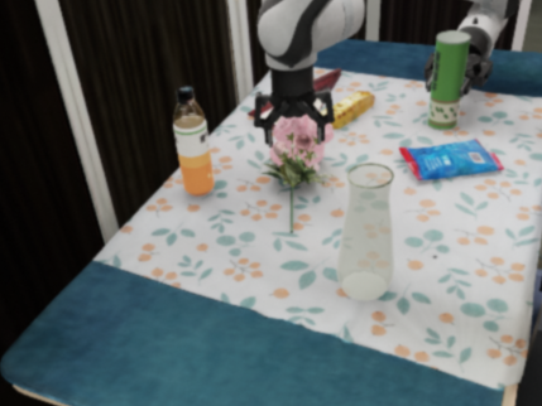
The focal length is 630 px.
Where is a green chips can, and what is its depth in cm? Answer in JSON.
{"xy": [446, 71], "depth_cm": 129.4}
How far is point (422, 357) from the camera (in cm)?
89.9
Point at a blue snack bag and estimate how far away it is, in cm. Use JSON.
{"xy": [483, 162], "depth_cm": 123.4}
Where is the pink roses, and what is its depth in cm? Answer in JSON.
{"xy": [305, 155], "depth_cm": 129.2}
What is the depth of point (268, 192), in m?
1.258
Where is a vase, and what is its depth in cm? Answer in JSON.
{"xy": [365, 192], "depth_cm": 87.5}
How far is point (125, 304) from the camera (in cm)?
104.3
